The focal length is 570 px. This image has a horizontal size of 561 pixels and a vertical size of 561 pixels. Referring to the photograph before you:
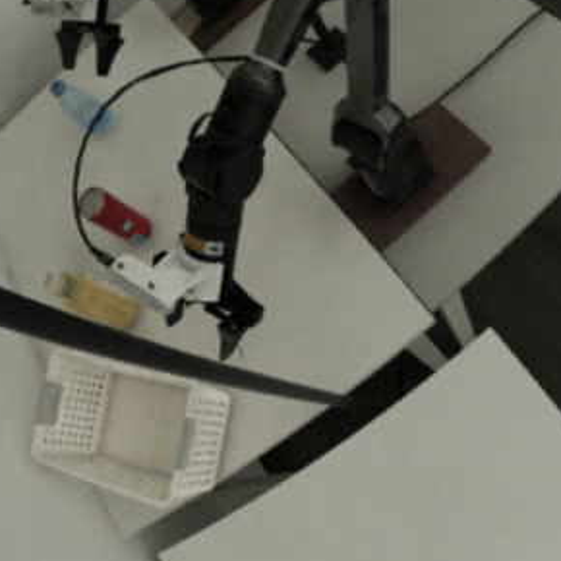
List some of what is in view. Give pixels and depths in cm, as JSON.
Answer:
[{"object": "yellow juice bottle", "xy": [88, 289], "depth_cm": 85.1}, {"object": "white basket", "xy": [171, 413], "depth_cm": 89.0}, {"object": "red soda can", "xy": [93, 198], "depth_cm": 88.3}]

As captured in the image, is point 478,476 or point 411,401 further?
point 411,401

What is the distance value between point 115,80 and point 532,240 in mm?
1140

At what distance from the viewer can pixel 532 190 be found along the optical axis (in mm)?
803

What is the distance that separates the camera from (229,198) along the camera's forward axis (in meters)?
0.530

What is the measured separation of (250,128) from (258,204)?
426 mm

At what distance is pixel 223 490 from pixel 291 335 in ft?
1.497

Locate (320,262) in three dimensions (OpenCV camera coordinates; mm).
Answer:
(60, -27, 866)

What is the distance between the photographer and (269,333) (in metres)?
0.867

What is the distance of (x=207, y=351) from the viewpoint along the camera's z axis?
0.898 metres

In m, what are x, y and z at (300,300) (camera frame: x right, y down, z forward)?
(0.031, 0.031, 0.862)

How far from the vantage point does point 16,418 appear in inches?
33.11

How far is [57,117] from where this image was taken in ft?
3.941

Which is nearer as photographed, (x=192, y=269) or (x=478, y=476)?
(x=192, y=269)

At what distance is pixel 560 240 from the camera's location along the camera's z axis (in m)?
1.416

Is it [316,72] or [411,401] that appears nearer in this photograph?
[411,401]

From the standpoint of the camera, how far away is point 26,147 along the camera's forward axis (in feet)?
3.986

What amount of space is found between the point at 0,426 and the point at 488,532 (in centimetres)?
70.7
